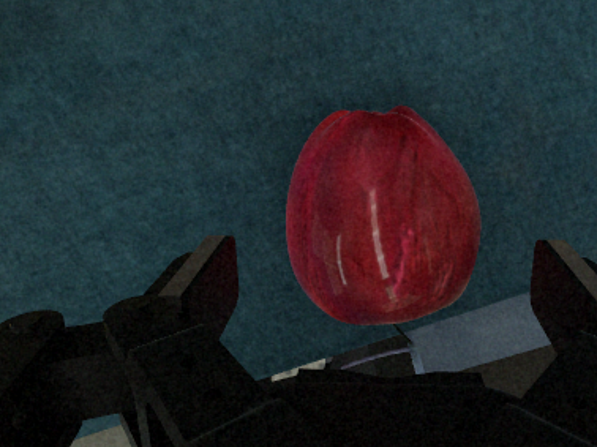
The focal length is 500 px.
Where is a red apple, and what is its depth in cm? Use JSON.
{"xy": [379, 237], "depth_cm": 16.9}
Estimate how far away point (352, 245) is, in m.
0.170
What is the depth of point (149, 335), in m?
0.092
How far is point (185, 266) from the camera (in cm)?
12.2
